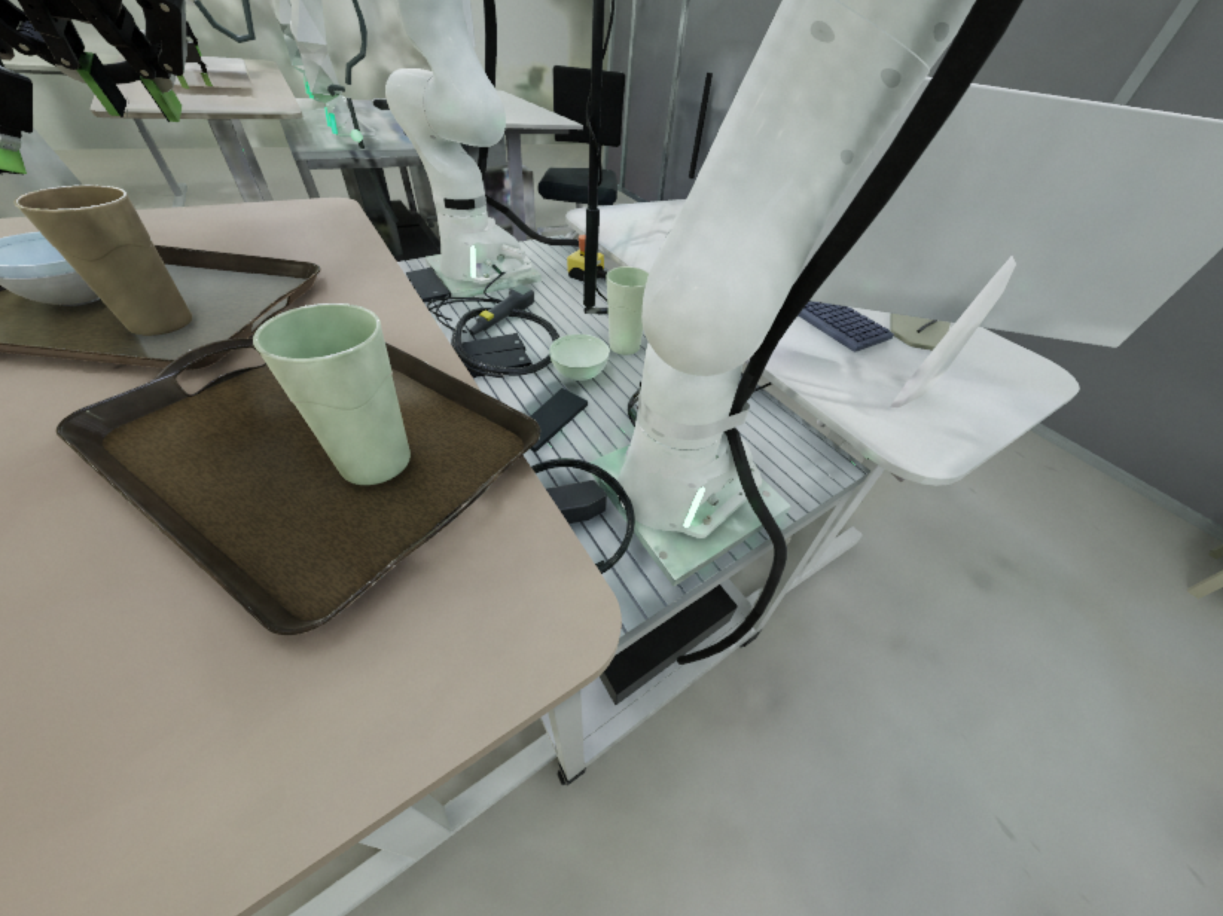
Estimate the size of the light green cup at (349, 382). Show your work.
Physical span ≈ 16.9 cm
Opposite edges: (300, 308), (406, 466)
Span in the image = √((406 − 300)² + (466 − 308)²) = 190 px
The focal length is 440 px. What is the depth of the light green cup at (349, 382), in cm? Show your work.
Depth = focal length × physical span / span in the image = 440 × 16.9 / 190 = 39.1 cm
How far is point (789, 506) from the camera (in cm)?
65.4
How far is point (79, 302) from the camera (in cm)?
60.5
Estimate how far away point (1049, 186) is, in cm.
61.1
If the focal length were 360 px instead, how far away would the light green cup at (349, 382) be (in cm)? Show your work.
Depth = focal length × physical span / span in the image = 360 × 16.9 / 190 = 32.0 cm
